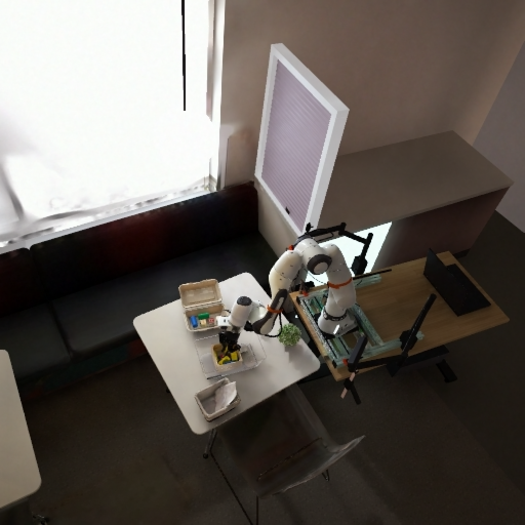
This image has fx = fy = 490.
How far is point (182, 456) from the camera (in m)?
2.904
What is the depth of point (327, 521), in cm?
274.9
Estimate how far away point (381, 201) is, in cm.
335.9
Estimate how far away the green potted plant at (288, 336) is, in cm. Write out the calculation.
Physical size ≈ 11.9 cm
Endpoints: (285, 345), (294, 325)
Apparent size = √((294 - 285)² + (345 - 325)²) = 22 px
Depth = focal length × physical size / apparent size = 490 × 11.9 / 22 = 265.0 cm
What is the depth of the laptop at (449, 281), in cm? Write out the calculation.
Physical size ≈ 43.3 cm
Endpoints: (427, 256), (474, 310)
Apparent size = √((474 - 427)² + (310 - 256)²) = 72 px
Depth = focal length × physical size / apparent size = 490 × 43.3 / 72 = 294.7 cm
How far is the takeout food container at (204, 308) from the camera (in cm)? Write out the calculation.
Physical size ≈ 28.5 cm
Endpoints: (199, 282), (209, 329)
Apparent size = √((209 - 199)² + (329 - 282)²) = 48 px
Depth = focal length × physical size / apparent size = 490 × 28.5 / 48 = 290.9 cm
